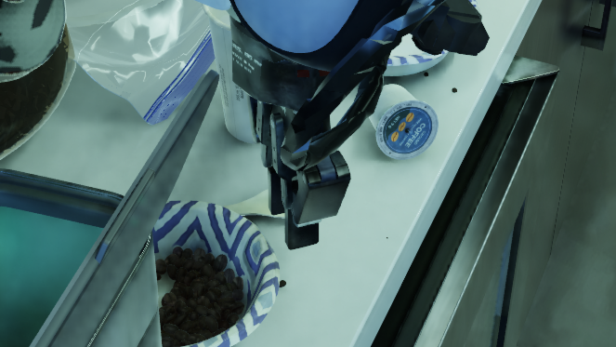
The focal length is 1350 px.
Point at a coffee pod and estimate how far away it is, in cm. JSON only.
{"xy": [412, 128], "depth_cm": 102.7}
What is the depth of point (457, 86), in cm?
111.5
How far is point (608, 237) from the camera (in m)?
2.248
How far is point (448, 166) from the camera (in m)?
1.049
